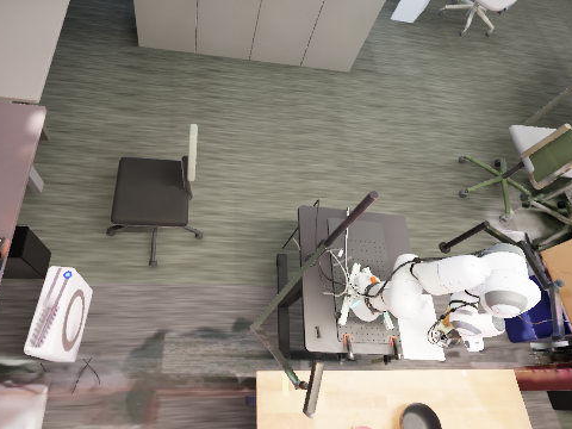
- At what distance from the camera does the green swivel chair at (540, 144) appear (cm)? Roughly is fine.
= 263
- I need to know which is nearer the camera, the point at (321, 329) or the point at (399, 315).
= point at (399, 315)
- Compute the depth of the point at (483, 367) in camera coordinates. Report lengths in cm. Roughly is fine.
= 251
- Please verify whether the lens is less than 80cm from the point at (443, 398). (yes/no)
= no
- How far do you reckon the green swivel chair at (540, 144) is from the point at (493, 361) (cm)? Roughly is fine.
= 152
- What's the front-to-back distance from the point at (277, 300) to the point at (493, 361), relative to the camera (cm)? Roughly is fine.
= 117
